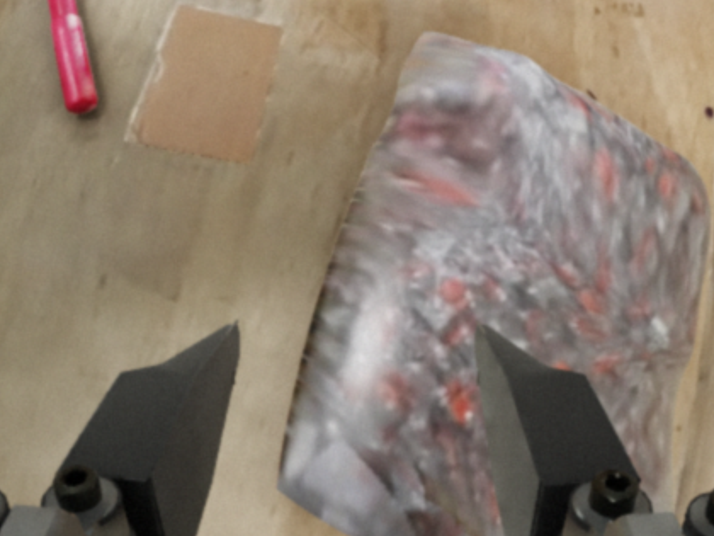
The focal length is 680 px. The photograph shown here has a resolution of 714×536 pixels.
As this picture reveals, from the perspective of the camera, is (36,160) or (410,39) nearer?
(36,160)

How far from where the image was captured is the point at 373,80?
32.1 cm

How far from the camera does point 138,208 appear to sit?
29.5cm

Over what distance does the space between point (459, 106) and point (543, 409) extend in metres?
0.211

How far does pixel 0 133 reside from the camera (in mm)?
292

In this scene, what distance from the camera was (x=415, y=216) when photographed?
265 mm

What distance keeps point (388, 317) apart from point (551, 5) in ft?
0.687

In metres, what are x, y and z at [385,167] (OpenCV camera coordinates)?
(0.011, -0.041, 0.274)

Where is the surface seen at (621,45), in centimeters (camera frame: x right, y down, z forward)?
(14.9, -12.5, 34.7)

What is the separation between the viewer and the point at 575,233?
0.268 meters

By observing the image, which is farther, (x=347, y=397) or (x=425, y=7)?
(x=425, y=7)

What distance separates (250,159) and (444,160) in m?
0.092

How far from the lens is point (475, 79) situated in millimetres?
284

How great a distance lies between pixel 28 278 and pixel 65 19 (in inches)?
4.90

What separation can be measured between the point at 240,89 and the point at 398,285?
127 mm

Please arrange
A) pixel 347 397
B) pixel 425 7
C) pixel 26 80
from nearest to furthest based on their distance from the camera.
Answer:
pixel 347 397 → pixel 26 80 → pixel 425 7

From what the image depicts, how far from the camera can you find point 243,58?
1.031ft

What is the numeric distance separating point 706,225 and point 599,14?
13.9 centimetres

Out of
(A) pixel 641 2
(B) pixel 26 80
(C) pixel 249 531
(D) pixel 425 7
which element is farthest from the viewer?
(A) pixel 641 2

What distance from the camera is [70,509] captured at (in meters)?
0.065

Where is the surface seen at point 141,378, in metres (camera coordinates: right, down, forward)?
(-0.032, 0.017, 0.096)

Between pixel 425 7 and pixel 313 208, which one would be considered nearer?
pixel 313 208

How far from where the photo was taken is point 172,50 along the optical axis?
0.310 meters
